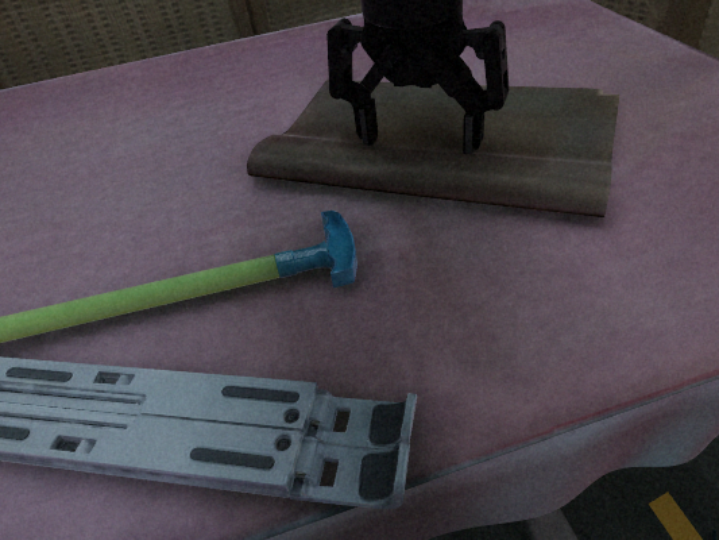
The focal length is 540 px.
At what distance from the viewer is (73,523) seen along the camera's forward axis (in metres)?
0.280

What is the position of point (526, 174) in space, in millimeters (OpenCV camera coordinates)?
(128, -73, 410)

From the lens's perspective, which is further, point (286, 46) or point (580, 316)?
point (286, 46)

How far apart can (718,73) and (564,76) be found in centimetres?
15.0

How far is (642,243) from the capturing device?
14.84 inches

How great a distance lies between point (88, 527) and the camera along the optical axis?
0.277m

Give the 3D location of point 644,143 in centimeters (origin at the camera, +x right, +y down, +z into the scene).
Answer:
(25.0, -11.1, 46.7)

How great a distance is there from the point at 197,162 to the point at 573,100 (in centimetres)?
37.7

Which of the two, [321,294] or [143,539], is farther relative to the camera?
[321,294]

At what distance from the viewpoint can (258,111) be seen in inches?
23.79

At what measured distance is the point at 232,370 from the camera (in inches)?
13.37

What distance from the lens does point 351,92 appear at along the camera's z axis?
462 mm

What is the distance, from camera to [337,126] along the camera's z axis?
545 millimetres

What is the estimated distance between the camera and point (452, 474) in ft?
0.922

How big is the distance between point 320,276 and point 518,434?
0.178 metres

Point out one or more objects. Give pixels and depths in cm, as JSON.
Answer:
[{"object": "long tubular toy", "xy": [122, 301], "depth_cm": 37.1}, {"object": "white folded laptop stand", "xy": [289, 456], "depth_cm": 27.2}]

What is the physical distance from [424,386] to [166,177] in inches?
13.53

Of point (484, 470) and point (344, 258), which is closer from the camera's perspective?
point (484, 470)
